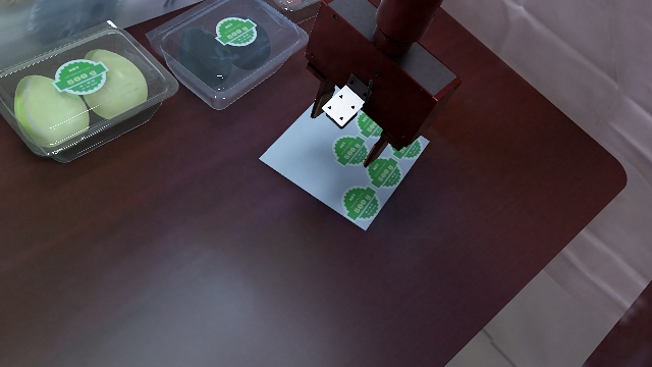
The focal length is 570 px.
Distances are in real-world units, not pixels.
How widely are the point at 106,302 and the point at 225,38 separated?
33.9cm

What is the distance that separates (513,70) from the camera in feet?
2.991

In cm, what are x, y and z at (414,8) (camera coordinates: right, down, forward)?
(7.1, -14.0, 46.0)

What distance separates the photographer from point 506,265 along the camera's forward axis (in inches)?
27.68

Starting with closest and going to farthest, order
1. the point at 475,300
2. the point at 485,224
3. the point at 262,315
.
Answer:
the point at 262,315 < the point at 475,300 < the point at 485,224

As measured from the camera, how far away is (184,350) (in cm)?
56.3

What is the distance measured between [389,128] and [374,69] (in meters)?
0.062

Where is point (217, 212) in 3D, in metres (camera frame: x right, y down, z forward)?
(-0.124, 0.033, 0.655)

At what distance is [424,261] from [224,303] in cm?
24.0

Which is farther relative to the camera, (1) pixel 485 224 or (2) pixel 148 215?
(1) pixel 485 224

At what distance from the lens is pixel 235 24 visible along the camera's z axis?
0.720m

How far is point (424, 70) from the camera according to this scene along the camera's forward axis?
1.675ft

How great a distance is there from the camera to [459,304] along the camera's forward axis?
0.659 metres

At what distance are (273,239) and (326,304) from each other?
0.096m

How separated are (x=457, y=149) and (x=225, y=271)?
36.8cm

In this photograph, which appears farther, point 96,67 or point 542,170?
point 542,170

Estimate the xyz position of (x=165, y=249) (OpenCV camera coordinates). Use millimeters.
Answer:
(-173, 71, 617)

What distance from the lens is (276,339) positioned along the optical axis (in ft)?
1.933

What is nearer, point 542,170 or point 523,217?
point 523,217

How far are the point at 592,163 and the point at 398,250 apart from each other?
0.356 metres

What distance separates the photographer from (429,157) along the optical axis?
772mm

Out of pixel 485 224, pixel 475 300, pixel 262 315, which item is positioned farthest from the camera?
pixel 485 224

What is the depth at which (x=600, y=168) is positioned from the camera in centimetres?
83.3
